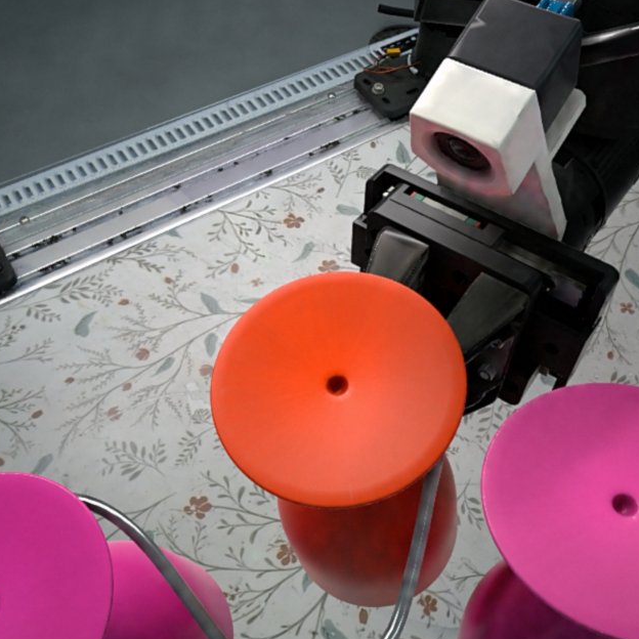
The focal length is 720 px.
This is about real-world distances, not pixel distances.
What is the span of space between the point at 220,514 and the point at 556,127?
0.41m

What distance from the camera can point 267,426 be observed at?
8.22 inches

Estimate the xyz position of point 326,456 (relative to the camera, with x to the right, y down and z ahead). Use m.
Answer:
(0.002, 0.038, 0.202)

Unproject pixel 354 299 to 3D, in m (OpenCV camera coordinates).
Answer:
(0.011, -0.006, 0.225)

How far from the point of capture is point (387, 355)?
216 millimetres

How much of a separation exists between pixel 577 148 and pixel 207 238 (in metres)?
0.44

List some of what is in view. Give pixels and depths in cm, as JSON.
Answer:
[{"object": "metal wine glass rack", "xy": [112, 516], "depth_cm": 21.7}, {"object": "orange wine glass", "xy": [359, 381], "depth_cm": 21.4}]

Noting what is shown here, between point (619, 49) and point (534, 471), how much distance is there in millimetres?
130

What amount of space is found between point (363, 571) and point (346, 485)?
4.09 inches

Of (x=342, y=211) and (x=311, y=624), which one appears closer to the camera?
(x=311, y=624)

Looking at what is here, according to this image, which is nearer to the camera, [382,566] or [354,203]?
[382,566]

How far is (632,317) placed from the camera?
2.163 feet

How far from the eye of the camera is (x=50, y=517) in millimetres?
212

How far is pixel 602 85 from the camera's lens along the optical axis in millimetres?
269

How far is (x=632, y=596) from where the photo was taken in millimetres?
173

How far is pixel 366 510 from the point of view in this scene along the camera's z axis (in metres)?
0.26

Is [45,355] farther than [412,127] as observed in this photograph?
Yes

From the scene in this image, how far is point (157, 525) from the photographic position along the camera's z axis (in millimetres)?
531
